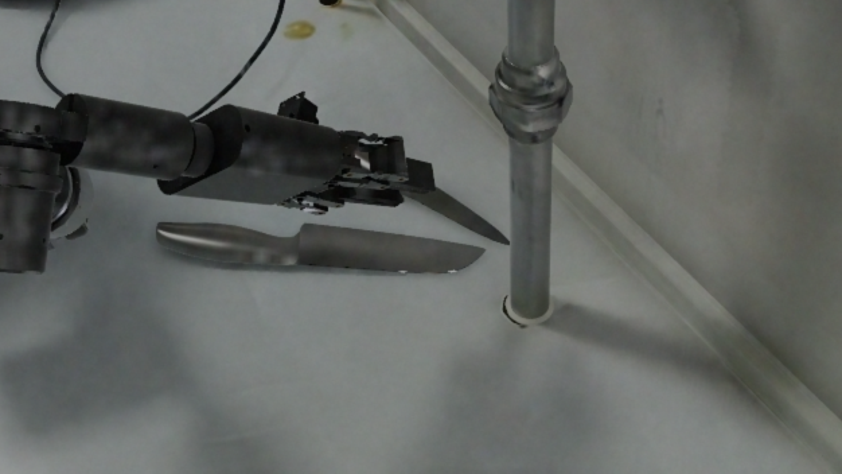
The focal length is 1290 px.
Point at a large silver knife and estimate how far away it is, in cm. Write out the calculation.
Position in the image: (331, 247)
Opposite edges: (156, 236), (481, 255)
Size in the image = √((481 − 156)² + (255 − 236)²) = 326 px
True size ≈ 29.5 cm
Distance from the camera = focal length × true size / size in the image = 1290 × 29.5 / 326 = 116.7 cm
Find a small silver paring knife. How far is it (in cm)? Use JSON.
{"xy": [490, 232], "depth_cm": 117.2}
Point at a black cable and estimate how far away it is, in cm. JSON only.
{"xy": [257, 53], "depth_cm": 116.3}
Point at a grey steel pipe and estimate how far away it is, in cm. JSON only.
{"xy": [523, 113], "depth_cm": 92.8}
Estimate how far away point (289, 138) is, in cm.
88.3
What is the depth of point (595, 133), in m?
1.13
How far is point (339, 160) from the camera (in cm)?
91.5
